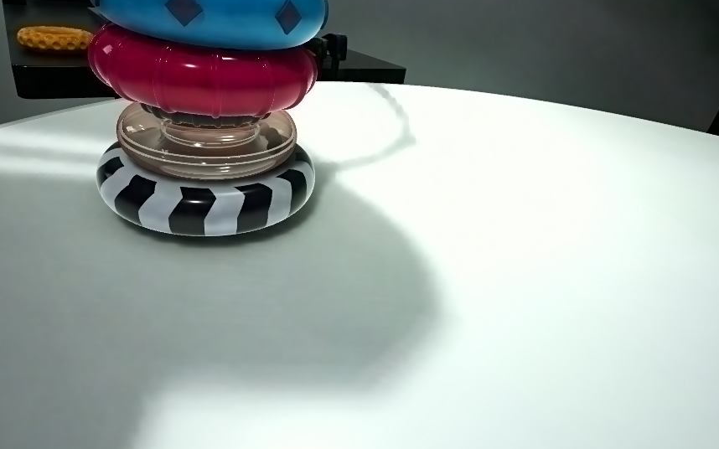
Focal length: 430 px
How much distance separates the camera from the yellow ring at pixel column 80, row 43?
52.4 centimeters

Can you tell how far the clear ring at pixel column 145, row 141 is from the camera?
17.2 centimeters

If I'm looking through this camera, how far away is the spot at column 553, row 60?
162.2 centimeters

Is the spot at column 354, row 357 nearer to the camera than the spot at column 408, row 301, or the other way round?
The spot at column 354, row 357

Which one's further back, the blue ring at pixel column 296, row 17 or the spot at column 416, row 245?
The spot at column 416, row 245

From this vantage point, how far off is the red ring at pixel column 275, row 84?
16.5 centimeters

